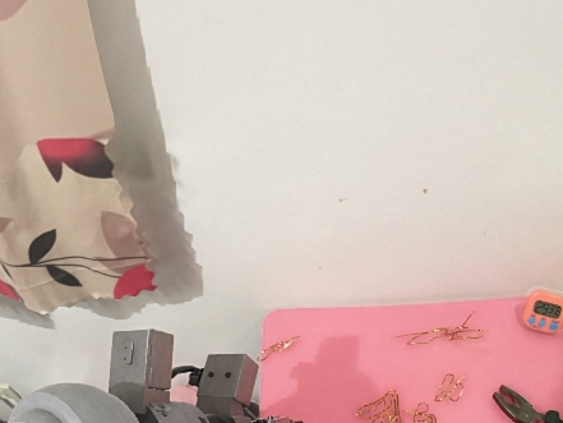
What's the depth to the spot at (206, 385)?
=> about 393 millimetres
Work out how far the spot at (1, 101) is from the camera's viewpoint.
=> about 412 millimetres
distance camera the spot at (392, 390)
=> about 546 millimetres
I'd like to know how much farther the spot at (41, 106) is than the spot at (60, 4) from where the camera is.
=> about 62 millimetres
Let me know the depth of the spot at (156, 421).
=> about 277 millimetres
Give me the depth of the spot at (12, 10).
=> about 352 millimetres
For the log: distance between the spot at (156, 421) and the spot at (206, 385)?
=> about 119 millimetres
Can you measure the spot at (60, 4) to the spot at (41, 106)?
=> about 108 millimetres
